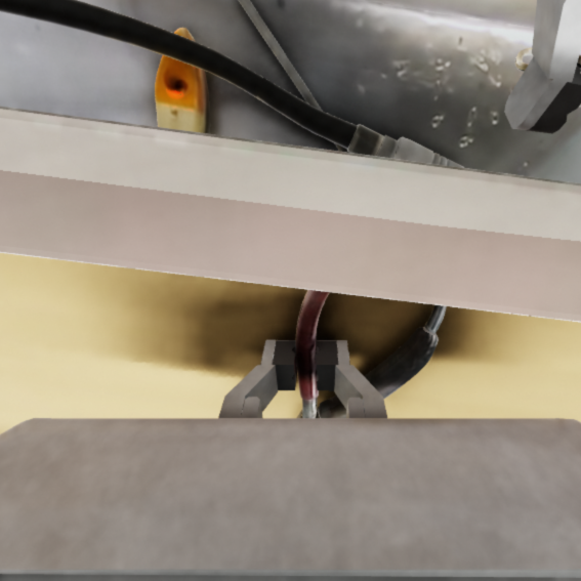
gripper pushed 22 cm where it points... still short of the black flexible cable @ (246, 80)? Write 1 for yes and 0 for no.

0

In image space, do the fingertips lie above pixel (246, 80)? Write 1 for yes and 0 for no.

0

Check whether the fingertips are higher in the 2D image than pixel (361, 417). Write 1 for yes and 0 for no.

1

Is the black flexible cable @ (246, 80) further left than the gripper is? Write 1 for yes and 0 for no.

1

